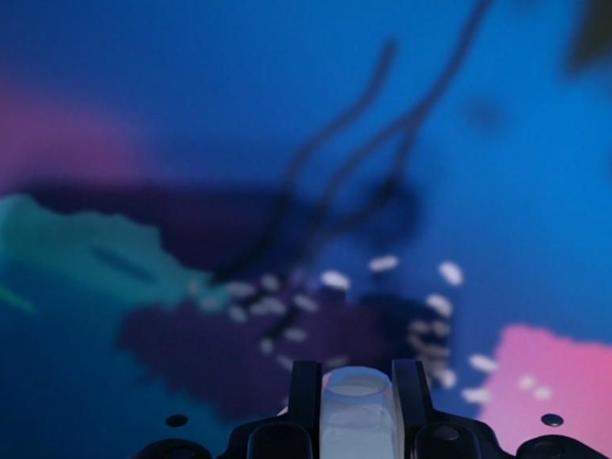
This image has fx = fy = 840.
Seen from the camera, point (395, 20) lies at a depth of 271 mm.
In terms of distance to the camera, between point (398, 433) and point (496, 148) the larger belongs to point (496, 148).
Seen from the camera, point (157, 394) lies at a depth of 306 mm.
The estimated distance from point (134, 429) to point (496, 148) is 164 mm.
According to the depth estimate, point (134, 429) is 310 mm from the camera.
